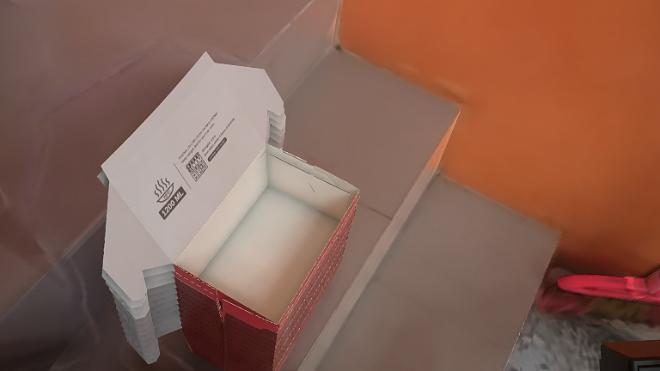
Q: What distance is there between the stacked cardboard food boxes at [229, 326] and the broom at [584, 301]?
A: approximately 68.2 centimeters
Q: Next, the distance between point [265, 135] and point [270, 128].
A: approximately 3.0 centimeters
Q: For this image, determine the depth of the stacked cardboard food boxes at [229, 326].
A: approximately 66.3 centimeters
